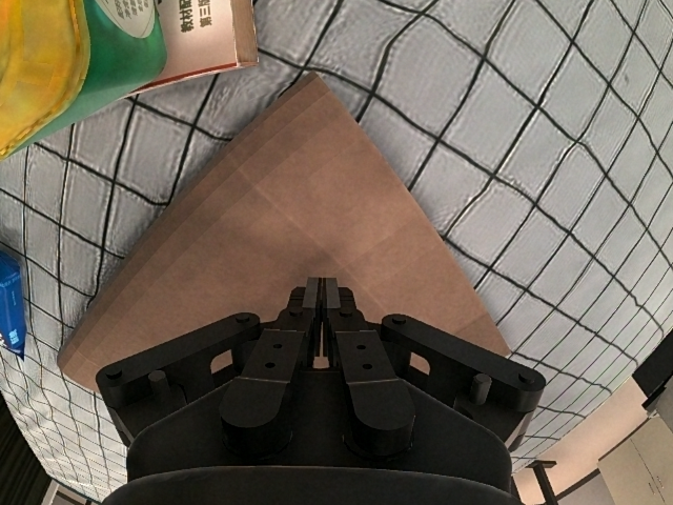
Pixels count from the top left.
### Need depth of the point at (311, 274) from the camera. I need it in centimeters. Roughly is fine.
18 centimeters

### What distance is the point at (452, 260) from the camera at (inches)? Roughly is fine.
7 inches

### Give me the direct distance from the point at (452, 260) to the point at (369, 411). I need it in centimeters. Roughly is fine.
14 centimeters

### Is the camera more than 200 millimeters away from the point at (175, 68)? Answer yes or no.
no

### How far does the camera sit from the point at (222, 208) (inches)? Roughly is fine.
6 inches

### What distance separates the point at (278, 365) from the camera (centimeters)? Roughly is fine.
8 centimeters

